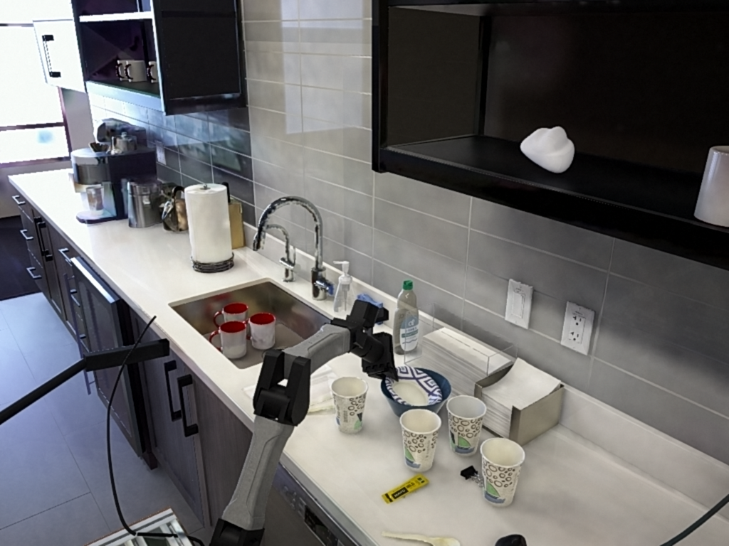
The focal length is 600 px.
Q1. Checking: how far is the napkin holder at pixel (x=532, y=426) from my camera right now?
A: 40 centimetres
B: 22 centimetres
C: 75 centimetres
D: 138 centimetres
A1. D

Q2. Which is closest to the camera between the cup at pixel (x=509, y=457) and the paper towel roll at pixel (x=201, y=202)?
A: the cup
B: the paper towel roll
A2. A

Q3. What's the z-distance of the point at (x=552, y=278) from the camera?
A: 70 centimetres
B: 140 centimetres
C: 17 centimetres
D: 34 centimetres
A3. B

